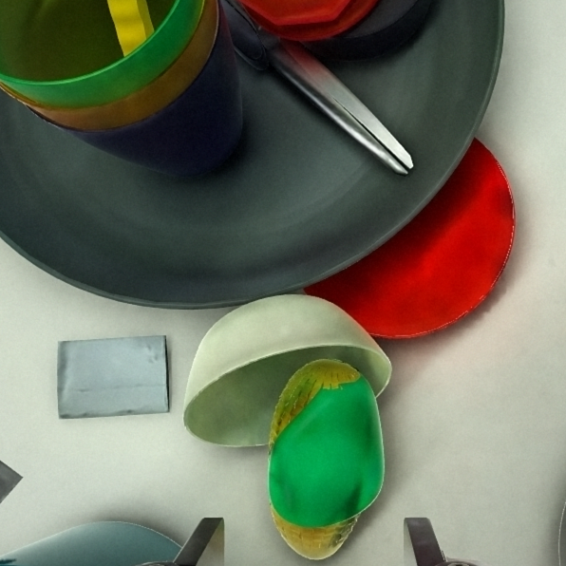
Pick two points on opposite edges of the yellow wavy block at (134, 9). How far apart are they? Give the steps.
Real size: about 1.4 cm
Opposite edges: (112, 17), (147, 6)
Size in pixels = sqrt((147 - 112)^2 + (17 - 6)^2) = 37 px
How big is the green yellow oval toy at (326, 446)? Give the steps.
Real size: about 8.2 cm
Opposite edges: (326, 358), (326, 557)
Size in pixels = 557 - 358 = 199 px
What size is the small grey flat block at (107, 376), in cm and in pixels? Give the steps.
Real size: about 5.3 cm
Opposite edges: (57, 380), (168, 373)
Size in pixels = sqrt((168 - 57)^2 + (380 - 373)^2) = 111 px
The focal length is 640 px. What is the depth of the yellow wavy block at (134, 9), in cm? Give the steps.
Distance from the camera = focal length * real size / size in pixels = 640 * 1.4 / 37 = 24.2 cm
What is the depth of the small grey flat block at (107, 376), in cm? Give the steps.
Distance from the camera = focal length * real size / size in pixels = 640 * 5.3 / 111 = 30.6 cm
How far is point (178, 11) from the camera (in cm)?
18.2
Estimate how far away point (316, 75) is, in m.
0.28
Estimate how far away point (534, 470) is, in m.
0.27
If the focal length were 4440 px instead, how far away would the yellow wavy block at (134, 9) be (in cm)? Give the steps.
Distance from the camera = focal length * real size / size in pixels = 4440 * 1.4 / 37 = 168.0 cm
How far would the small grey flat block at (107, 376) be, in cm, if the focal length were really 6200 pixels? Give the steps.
Distance from the camera = focal length * real size / size in pixels = 6200 * 5.3 / 111 = 296.0 cm
